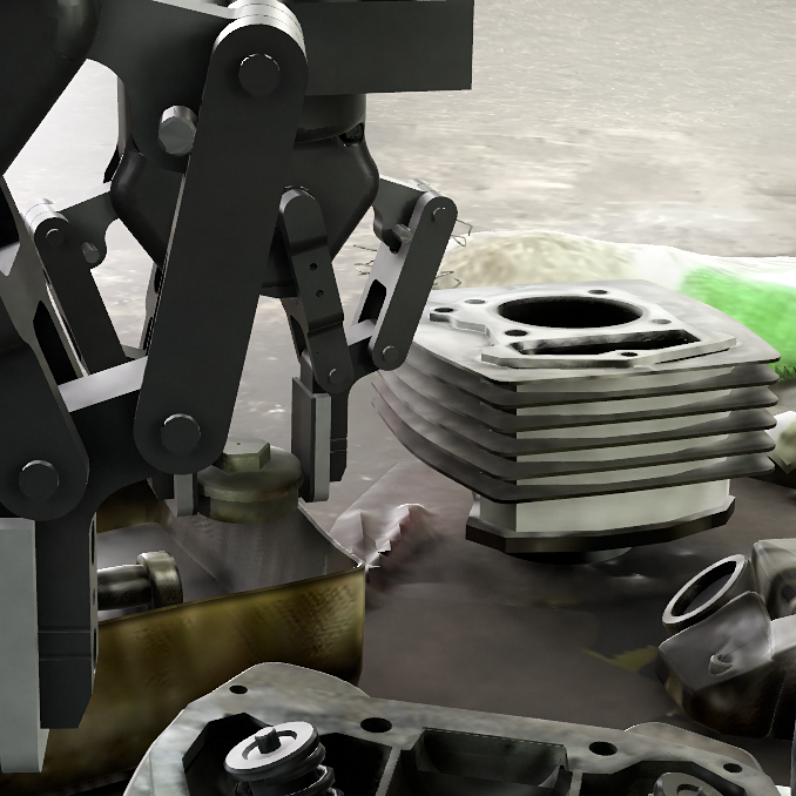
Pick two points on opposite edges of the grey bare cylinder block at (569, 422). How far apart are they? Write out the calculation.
Real size ≈ 15.3 cm
Endpoints: (391, 431), (769, 413)
Apparent size = √((769 − 391)² + (431 − 413)²) = 378 px
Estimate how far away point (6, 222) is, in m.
0.289
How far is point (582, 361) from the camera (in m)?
0.790
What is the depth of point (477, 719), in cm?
53.8
